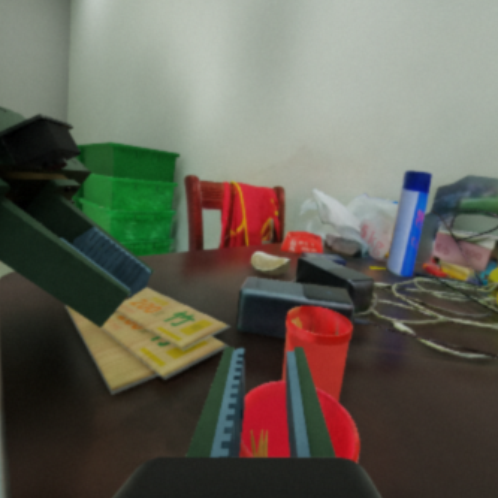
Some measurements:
Looking at the image, is the toothpick packet at (181, 328) situated on the gripper's left or right? Answer: Left
I want to know how far the toothpick packet at (181, 328) is from the camera. In centimetres, please. Answer: 28.8cm
